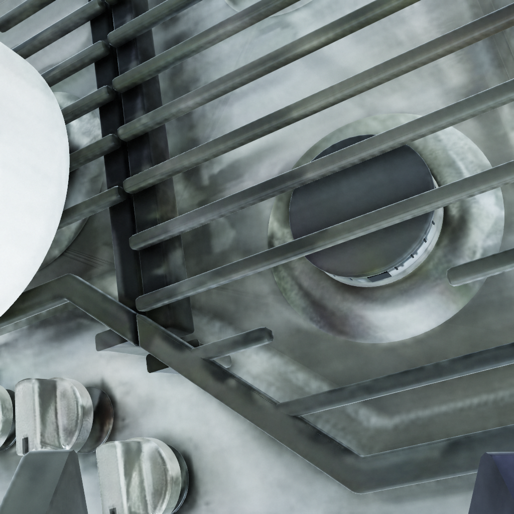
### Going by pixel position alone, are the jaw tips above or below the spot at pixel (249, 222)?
Below.

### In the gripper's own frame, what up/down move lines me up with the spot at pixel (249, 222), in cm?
7.4 centimeters down.

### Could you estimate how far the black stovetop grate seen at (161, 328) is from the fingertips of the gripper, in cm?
21.6 centimeters.

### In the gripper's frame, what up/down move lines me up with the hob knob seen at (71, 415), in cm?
15.1 centimeters down.

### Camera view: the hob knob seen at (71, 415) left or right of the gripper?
Left.

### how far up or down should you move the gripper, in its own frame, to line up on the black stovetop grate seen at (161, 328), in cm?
9.6 centimeters down.

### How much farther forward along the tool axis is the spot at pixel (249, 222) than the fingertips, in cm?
27.0 centimeters.

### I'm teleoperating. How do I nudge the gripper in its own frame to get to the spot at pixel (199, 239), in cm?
3.9 centimeters left, then 8.9 centimeters down, then 27.8 centimeters forward.

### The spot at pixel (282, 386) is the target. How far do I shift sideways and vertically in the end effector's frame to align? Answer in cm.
1.1 centimeters right, then 13.2 centimeters down.

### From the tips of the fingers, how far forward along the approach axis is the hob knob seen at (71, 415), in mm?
187 millimeters.

